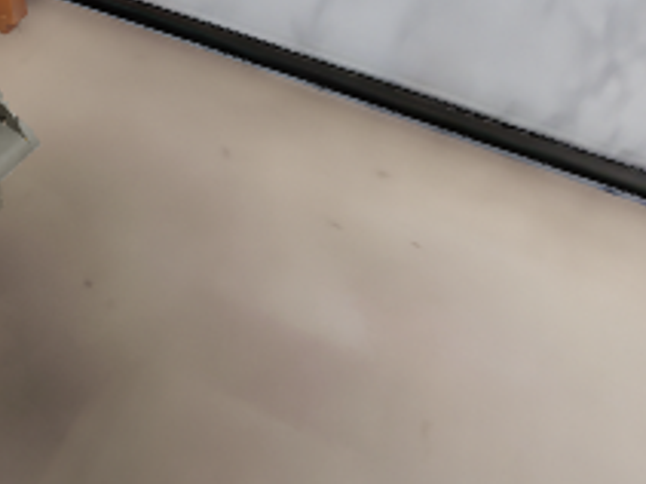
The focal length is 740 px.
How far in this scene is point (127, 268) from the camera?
83.5cm

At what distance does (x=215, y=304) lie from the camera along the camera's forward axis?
2.766 ft

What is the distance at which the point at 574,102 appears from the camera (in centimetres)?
113.3

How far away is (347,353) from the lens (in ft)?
2.819

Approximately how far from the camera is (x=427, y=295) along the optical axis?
3.144 ft

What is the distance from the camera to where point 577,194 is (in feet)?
3.902

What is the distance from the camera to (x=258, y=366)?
0.808m

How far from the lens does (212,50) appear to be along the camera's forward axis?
118.5cm
